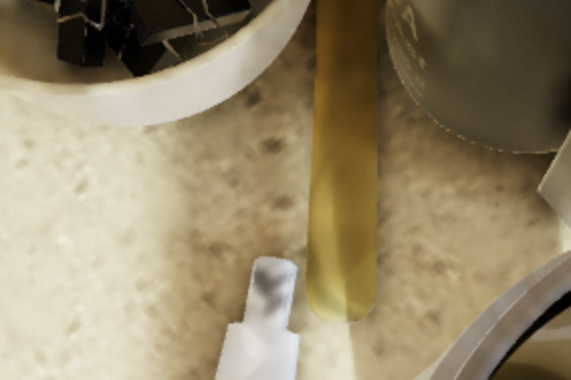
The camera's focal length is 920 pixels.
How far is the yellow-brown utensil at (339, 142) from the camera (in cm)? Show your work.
True size ≈ 2.4 cm
Edge pixels: (313, 142), (377, 143)
Size in the image = √((377 − 313)² + (143 − 142)²) = 64 px
Depth = focal length × true size ÷ size in the image = 920 × 2.4 ÷ 64 = 34.5 cm
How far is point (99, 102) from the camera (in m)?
0.275
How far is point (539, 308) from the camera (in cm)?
8.6
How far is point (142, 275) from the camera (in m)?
0.339
